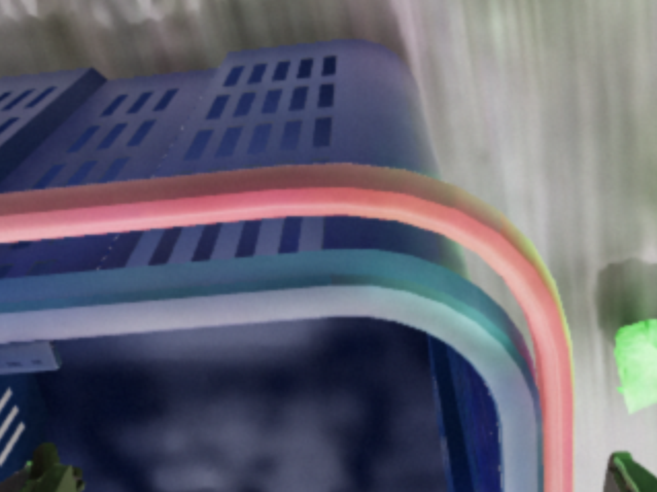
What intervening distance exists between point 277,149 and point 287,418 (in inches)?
6.20

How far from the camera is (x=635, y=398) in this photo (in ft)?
0.914

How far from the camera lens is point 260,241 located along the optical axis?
0.952 ft

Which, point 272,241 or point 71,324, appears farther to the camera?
point 272,241

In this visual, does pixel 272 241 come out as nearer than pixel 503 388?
No

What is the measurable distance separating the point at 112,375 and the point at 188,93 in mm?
115

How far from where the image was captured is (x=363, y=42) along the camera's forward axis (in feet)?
0.836

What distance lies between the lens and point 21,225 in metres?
0.127

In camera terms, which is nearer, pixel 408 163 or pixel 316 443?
pixel 408 163

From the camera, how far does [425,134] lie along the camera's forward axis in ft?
0.692

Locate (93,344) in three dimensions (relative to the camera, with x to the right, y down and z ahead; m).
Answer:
(-0.075, 0.032, 0.314)

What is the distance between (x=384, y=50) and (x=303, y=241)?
6.4 centimetres

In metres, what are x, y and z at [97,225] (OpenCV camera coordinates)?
(-0.029, -0.003, 0.126)

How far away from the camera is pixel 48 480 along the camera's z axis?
9.5cm

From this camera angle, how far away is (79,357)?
1.040 ft

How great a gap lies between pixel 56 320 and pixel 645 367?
0.194 m

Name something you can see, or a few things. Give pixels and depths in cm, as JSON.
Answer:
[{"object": "blue basket", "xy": [190, 311], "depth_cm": 12.8}]

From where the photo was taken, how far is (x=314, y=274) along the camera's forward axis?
0.409 ft
